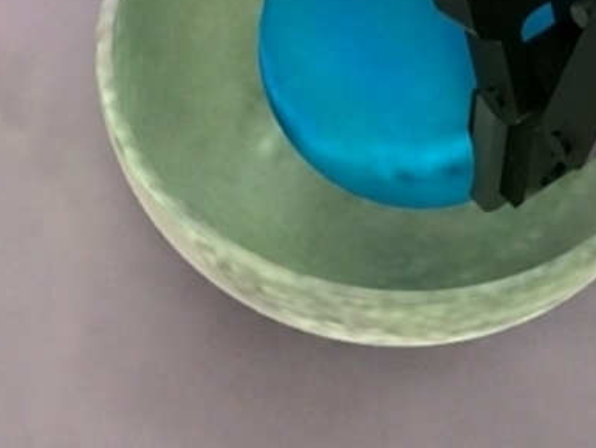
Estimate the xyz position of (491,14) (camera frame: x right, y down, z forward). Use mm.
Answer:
(35, -38, 726)

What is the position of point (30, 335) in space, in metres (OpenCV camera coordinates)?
(-0.054, 0.022, 0.806)

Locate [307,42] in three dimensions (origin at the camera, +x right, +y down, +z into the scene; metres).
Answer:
(0.002, -0.035, 0.769)

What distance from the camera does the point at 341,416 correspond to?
799mm

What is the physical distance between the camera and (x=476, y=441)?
2.614ft

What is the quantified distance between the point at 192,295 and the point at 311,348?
2.7cm

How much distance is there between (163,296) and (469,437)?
0.069m

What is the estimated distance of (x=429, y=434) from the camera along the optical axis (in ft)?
2.616

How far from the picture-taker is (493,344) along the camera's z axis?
31.86 inches

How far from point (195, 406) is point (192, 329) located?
0.018 m

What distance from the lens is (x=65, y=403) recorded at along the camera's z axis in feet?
2.618

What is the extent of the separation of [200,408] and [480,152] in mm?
81

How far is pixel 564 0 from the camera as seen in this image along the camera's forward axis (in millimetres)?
746

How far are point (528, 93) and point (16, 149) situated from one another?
0.446 feet

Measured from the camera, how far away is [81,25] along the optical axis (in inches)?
33.43

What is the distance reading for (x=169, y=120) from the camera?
806mm

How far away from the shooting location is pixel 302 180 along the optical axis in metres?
0.818
